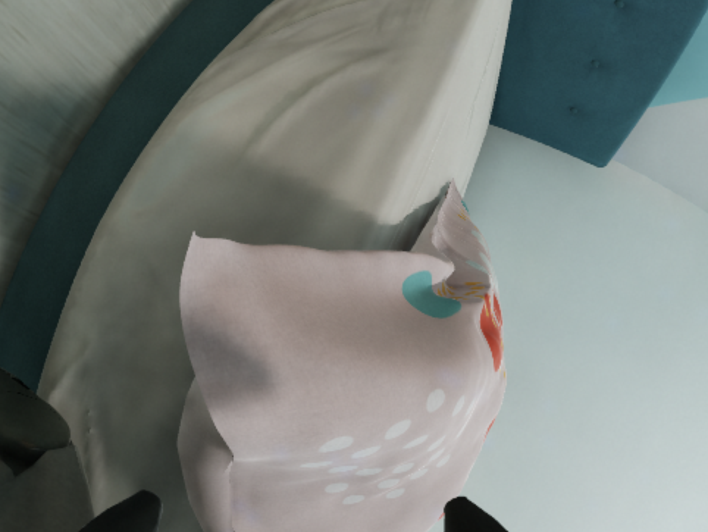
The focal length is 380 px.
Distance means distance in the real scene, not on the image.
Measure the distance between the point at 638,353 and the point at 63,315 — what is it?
1458 mm

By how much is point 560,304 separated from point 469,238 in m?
0.834

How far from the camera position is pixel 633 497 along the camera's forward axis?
87.2cm

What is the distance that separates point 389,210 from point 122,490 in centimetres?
34.2

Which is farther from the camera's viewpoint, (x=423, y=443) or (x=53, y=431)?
(x=53, y=431)

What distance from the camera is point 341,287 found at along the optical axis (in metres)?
0.168

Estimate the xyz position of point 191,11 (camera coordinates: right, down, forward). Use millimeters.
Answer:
(-244, -404, 469)

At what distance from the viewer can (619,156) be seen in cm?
120.1

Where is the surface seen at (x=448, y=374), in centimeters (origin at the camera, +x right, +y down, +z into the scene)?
(4.5, 5.1, 17.3)

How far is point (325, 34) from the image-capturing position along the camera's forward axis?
35.4 cm

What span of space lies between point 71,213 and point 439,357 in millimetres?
453

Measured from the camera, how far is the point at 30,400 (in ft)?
0.701

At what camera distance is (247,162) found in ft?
1.033

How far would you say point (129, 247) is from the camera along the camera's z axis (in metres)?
0.299

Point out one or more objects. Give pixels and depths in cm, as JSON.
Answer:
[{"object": "pink pillow", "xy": [381, 360], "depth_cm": 14.1}]

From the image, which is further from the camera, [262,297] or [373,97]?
[373,97]

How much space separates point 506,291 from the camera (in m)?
1.157

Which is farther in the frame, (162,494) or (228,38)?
(228,38)
